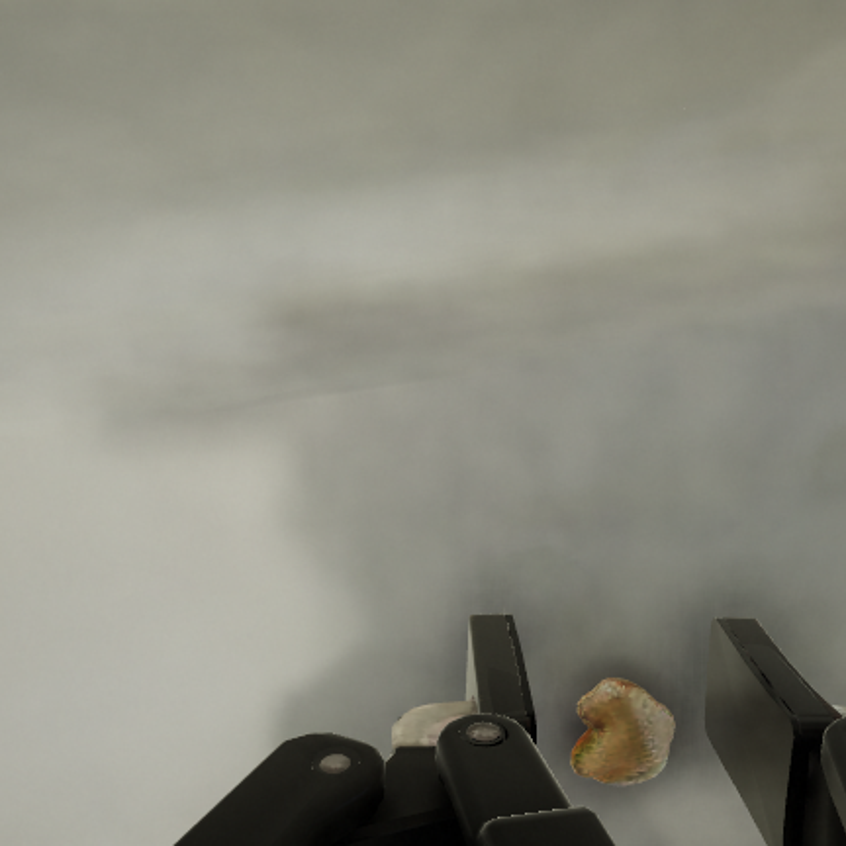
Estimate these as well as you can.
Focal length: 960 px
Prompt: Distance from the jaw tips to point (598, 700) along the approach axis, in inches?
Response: 0.2 in.

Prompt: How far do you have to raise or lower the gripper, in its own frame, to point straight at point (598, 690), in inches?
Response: Down: 0.3 in.

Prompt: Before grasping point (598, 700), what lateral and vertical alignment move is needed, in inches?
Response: Left: 0.0 in, down: 0.4 in.

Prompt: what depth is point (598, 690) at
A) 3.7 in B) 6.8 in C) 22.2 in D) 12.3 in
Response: B) 6.8 in

